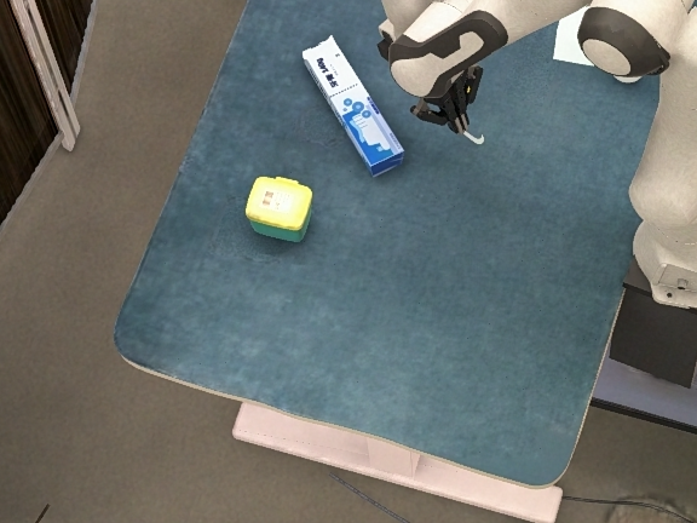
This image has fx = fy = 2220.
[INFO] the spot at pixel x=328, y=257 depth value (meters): 3.35
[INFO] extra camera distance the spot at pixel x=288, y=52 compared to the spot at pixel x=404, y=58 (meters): 0.48
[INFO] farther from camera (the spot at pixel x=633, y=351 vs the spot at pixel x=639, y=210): spot at pixel x=633, y=351
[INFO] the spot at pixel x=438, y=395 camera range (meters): 3.25
